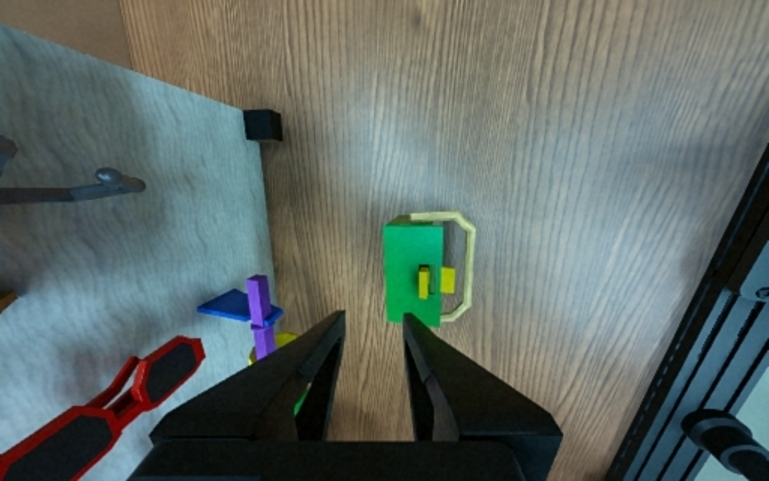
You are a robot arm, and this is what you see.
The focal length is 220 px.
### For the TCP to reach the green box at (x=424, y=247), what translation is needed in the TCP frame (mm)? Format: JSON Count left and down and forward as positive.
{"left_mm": -44, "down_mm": -7, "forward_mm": 101}

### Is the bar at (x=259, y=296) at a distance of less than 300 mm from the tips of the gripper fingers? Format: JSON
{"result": true}

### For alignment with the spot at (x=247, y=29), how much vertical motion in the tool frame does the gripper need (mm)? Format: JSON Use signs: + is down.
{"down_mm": -244}

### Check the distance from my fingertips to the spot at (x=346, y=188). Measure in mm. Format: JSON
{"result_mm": 216}

